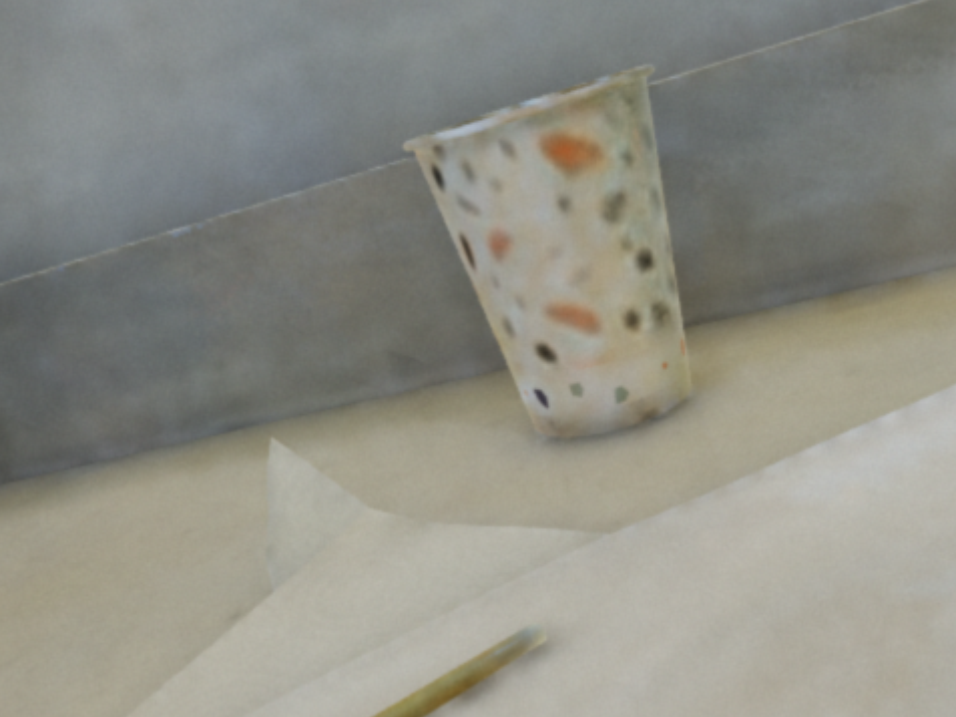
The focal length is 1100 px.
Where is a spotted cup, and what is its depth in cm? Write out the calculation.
Location: (553, 189)
Opposite edges: (526, 100), (629, 425)
Apparent span = sqrt((629 - 526)^2 + (425 - 100)^2) = 341 px
True span: about 11.4 cm
Depth = focal length * true span / apparent span = 1100 * 11.4 / 341 = 36.8 cm
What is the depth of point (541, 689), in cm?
20.9
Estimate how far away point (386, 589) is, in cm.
28.7
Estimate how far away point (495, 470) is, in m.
0.373
